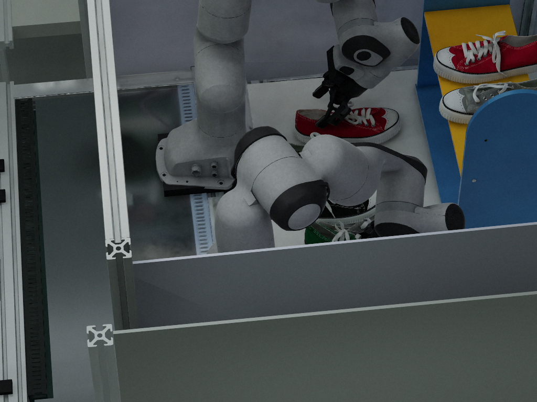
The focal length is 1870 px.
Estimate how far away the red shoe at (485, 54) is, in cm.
401.9
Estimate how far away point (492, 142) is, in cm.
387.1
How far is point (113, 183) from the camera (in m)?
3.05
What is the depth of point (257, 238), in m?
3.47
